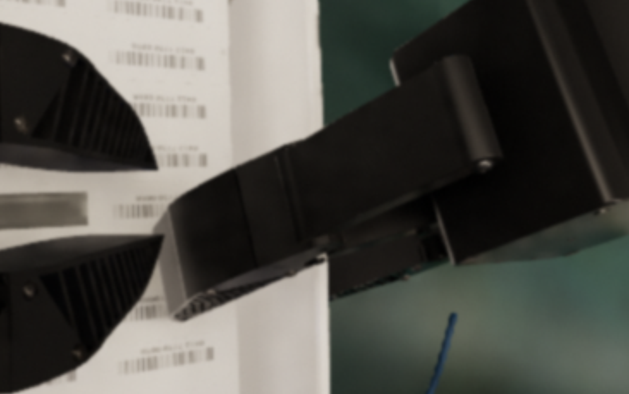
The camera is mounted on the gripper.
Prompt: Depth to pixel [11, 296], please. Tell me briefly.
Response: The z-distance from the camera to pixel [11, 296] is 4.9 inches.

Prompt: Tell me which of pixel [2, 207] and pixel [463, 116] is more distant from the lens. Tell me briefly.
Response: Of the two, pixel [2, 207] and pixel [463, 116], the farther is pixel [2, 207].

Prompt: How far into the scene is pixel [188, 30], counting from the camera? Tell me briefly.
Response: The distance between the lens and pixel [188, 30] is 8.9 inches.

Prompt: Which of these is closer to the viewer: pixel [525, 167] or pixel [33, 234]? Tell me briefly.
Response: Of pixel [525, 167] and pixel [33, 234], the camera is closer to pixel [525, 167].

